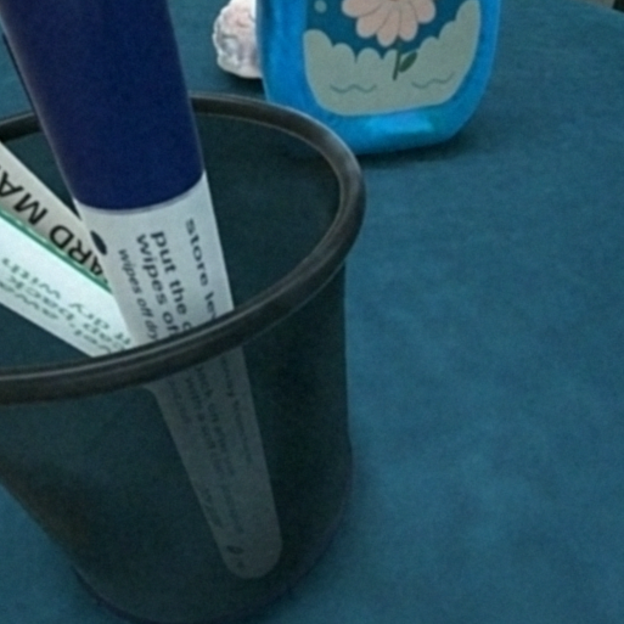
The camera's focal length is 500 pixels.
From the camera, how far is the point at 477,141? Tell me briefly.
Maybe 321 millimetres.
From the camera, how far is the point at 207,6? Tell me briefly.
Maybe 636 millimetres.
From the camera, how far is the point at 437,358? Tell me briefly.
Maybe 185 millimetres.
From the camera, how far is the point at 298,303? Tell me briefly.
Maybe 66 millimetres.
